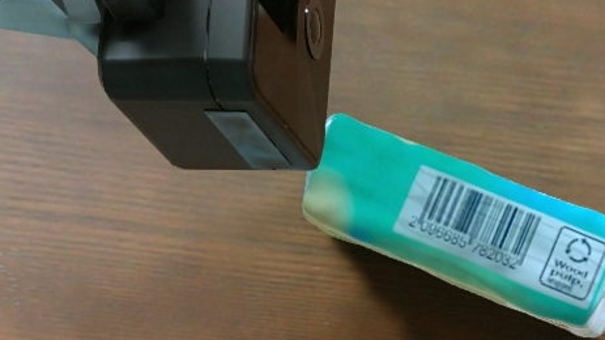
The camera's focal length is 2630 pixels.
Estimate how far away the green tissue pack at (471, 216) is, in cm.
60.7
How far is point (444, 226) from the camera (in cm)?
58.4
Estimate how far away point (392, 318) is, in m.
0.628
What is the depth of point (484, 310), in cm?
62.9
